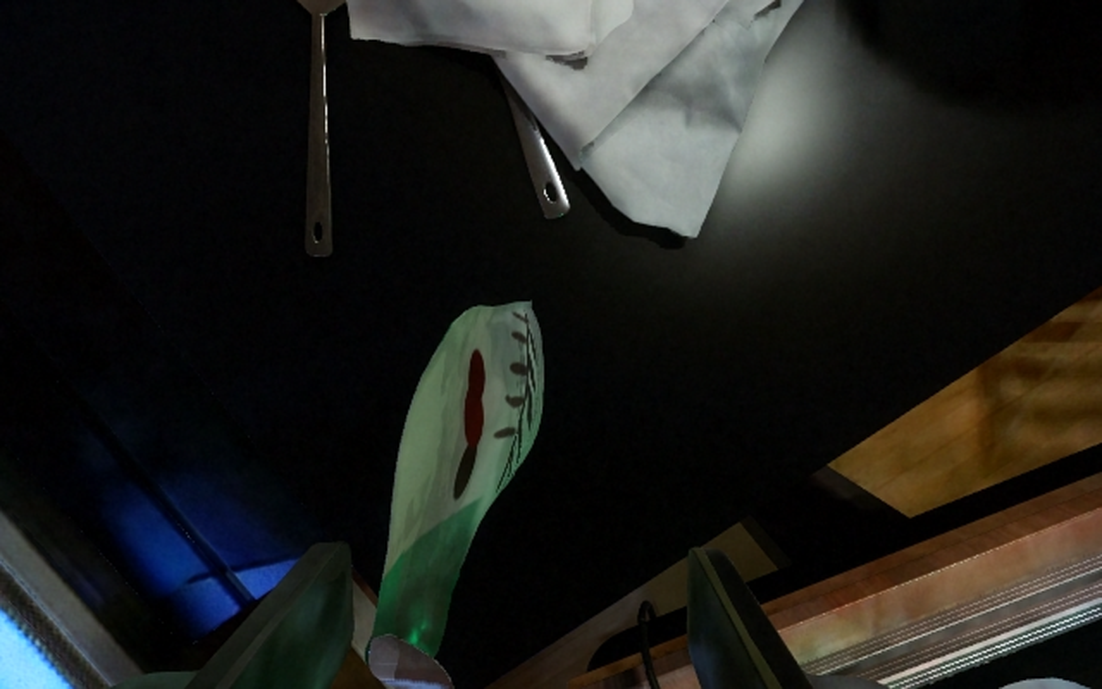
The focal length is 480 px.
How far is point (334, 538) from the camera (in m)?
0.363
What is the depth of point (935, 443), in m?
1.145
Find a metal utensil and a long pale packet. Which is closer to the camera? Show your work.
Metal utensil: at (543, 157), depth ≈ 32.6 cm
Long pale packet: at (464, 393), depth ≈ 18.9 cm
Comparison: 18.9 < 32.6
Closer: long pale packet
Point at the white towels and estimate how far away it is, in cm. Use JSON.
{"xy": [629, 121], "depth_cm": 31.5}
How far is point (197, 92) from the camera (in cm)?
32.3
